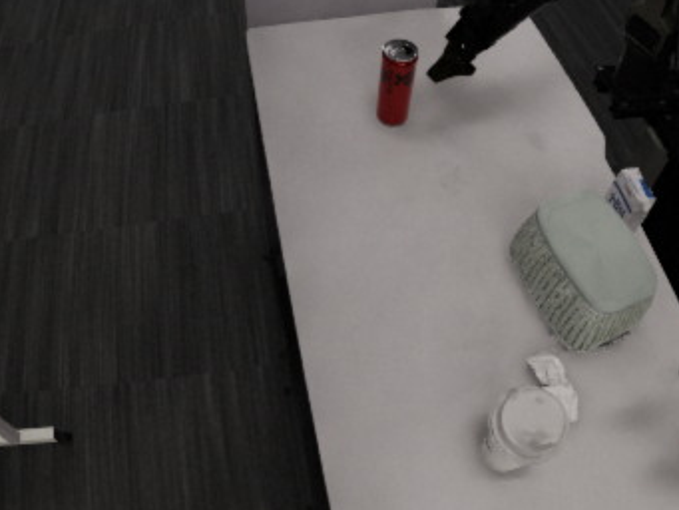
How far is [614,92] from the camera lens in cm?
108.3

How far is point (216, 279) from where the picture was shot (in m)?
1.729

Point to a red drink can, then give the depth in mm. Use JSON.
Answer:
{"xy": [393, 112], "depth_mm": 1010}

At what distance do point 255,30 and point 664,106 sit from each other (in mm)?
808

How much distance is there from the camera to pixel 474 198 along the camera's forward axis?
969 mm

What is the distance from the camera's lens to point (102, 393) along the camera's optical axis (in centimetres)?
153.2

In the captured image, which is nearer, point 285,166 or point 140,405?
point 285,166

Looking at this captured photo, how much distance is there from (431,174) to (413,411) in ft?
1.284

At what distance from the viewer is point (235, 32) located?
2.312 meters

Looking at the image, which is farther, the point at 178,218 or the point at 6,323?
the point at 178,218

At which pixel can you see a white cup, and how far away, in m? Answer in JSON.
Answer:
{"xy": [538, 431], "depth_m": 0.638}

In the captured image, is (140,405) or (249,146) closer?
(140,405)

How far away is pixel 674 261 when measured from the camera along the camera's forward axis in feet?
3.713

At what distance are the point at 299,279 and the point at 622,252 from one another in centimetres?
44.7

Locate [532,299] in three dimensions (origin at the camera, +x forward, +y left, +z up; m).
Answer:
(0.861, -0.271, -0.065)

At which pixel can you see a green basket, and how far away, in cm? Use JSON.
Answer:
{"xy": [608, 248], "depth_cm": 79.9}

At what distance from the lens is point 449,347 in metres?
0.831

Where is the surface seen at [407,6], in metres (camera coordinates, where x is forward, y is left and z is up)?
(1.221, -0.139, 0.507)

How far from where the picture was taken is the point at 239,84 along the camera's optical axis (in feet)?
7.060

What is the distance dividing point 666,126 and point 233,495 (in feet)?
4.085
